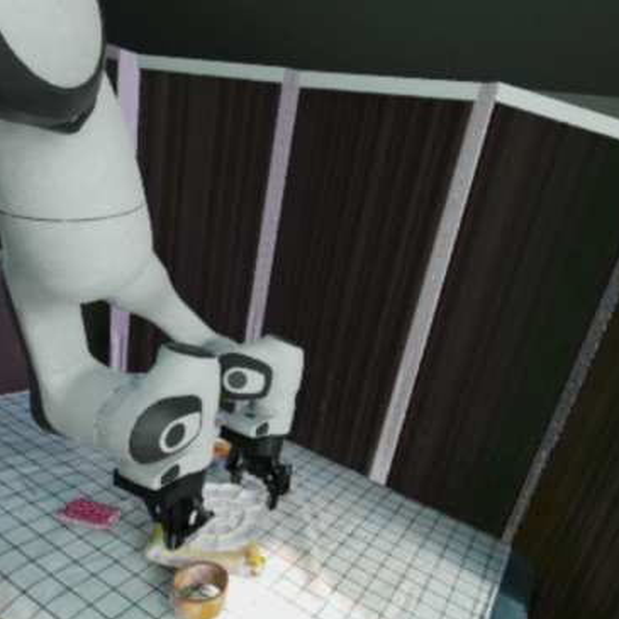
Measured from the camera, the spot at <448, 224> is 1070 mm away.
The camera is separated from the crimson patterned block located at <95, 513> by 792 mm.
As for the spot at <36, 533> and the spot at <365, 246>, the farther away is the spot at <365, 246>.
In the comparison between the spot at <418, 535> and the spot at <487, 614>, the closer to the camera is the spot at <487, 614>.
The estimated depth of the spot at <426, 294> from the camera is 1102 mm.
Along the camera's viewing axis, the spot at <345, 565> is 744 mm out.
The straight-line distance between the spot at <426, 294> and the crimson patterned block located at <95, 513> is 893 mm.
